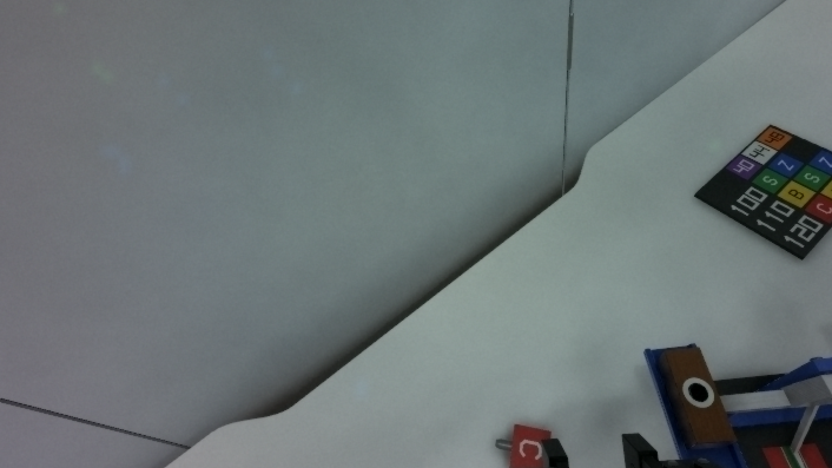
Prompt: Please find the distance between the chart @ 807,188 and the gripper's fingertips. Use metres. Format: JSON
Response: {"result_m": 0.330}

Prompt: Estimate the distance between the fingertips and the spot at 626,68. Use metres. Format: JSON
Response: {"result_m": 0.333}

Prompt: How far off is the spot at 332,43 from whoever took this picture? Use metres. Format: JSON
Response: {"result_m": 0.211}

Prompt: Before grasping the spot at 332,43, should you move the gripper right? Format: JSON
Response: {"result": false}

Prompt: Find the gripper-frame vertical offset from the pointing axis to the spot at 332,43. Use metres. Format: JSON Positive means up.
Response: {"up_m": 0.188}

